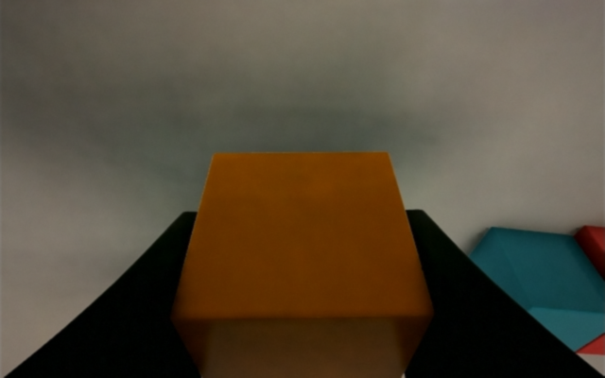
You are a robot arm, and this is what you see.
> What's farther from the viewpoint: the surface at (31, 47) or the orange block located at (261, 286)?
surface at (31, 47)
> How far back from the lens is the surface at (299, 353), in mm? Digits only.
64
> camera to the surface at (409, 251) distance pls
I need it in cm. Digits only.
6.3
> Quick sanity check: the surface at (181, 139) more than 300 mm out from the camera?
No.
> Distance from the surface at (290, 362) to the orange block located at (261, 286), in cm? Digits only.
1.9
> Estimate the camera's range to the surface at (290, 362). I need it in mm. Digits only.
66
